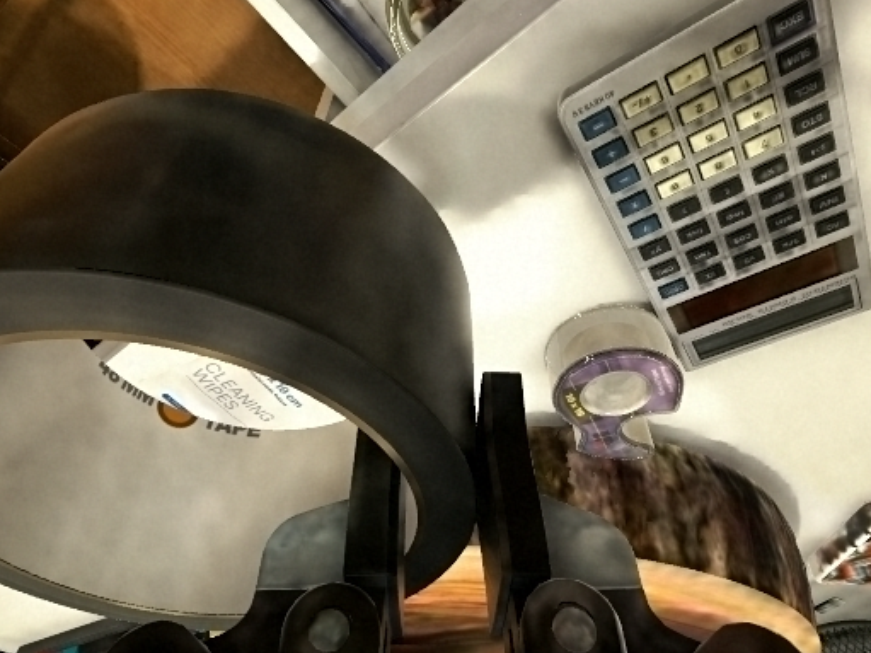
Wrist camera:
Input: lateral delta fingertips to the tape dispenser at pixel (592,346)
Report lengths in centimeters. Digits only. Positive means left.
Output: -6.1
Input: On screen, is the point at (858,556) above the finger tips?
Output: no
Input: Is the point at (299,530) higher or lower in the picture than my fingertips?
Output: lower
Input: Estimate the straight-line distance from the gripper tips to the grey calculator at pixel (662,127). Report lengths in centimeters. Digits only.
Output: 11.8
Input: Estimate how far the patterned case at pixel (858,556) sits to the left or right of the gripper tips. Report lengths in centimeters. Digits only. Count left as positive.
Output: -25.3
